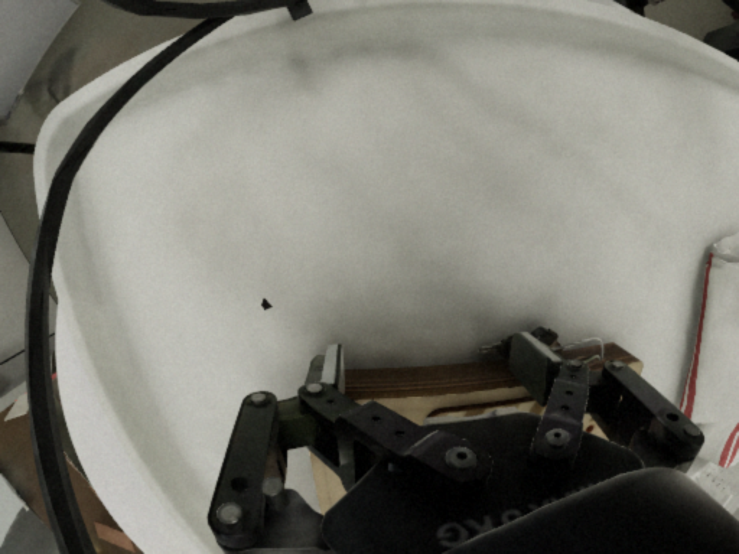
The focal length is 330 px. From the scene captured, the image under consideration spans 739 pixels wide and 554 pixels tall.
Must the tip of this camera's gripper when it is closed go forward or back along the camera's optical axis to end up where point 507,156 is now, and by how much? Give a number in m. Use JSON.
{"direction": "back", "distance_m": 0.019}

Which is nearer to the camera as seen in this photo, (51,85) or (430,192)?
(430,192)

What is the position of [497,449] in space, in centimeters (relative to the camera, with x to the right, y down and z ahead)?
(3.4, 4.5, 7.4)

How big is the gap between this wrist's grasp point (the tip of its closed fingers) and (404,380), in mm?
22

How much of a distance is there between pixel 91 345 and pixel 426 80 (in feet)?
0.77

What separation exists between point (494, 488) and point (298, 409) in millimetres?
67

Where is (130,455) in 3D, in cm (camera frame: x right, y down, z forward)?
(-15.8, 11.8, 15.4)

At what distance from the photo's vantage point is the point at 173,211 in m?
0.15

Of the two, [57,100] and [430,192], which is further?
[57,100]

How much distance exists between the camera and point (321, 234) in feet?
0.50

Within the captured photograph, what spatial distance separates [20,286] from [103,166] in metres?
1.35

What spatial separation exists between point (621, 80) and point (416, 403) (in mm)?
225

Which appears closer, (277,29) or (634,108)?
(277,29)

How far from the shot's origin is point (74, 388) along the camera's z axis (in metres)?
0.18

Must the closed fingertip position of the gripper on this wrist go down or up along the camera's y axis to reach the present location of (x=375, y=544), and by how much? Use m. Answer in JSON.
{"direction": "down", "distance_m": 0.016}

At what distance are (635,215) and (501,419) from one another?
0.17 metres

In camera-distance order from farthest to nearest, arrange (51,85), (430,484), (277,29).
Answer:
(51,85) → (277,29) → (430,484)

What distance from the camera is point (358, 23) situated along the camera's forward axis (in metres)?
0.12

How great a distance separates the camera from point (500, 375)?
0.499 ft

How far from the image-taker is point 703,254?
163 mm

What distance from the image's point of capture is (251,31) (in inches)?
4.24

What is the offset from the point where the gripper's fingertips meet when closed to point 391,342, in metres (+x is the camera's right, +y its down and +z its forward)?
(-0.018, -0.002, 0.002)

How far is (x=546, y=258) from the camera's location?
15.9 centimetres

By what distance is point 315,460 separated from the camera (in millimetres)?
148

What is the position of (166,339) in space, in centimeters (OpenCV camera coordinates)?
(-11.8, 3.6, 16.4)

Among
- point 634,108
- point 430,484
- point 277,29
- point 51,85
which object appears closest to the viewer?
point 430,484

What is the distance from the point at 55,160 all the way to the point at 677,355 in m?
0.46
